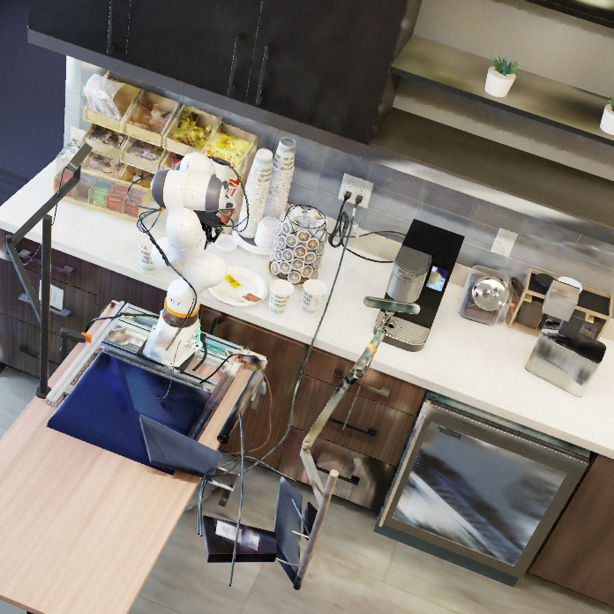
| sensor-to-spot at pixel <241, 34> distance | 309 centimetres |
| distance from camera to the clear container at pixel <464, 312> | 362 centimetres |
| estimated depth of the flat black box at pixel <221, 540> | 266 centimetres |
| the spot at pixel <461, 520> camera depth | 362 centimetres |
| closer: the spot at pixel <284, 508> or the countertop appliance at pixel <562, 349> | the spot at pixel <284, 508> |
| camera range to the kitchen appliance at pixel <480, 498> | 352 centimetres |
